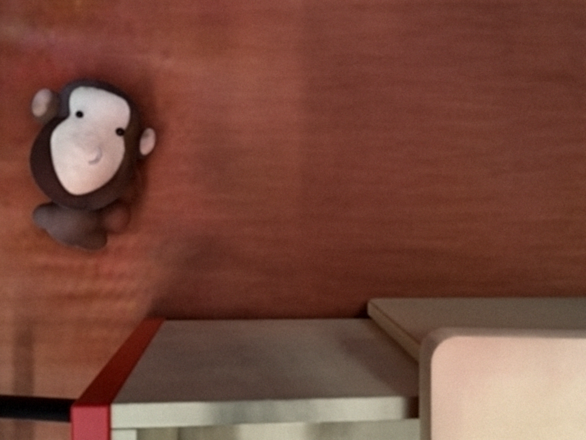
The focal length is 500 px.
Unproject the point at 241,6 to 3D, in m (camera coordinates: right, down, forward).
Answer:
(-0.021, -0.087, 0.203)

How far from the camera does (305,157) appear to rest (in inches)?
8.20

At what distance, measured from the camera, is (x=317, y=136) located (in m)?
0.21

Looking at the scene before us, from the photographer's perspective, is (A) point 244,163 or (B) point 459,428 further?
(A) point 244,163

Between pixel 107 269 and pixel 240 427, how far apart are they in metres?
0.08

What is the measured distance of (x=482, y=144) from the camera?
8.49 inches

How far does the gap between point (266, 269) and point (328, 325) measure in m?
0.04

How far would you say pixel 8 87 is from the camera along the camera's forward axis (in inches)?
7.70

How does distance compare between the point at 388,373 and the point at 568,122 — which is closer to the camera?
the point at 388,373

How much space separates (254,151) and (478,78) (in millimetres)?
101

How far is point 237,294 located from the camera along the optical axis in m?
0.21

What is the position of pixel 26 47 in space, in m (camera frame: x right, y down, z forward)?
(-0.104, -0.067, 0.195)

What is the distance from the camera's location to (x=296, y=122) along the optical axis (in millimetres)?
207

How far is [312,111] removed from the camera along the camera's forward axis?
20.8 cm

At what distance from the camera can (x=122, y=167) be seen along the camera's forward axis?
17.9 centimetres

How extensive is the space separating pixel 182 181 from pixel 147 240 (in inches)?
1.10

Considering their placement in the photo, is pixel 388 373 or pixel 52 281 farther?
pixel 52 281
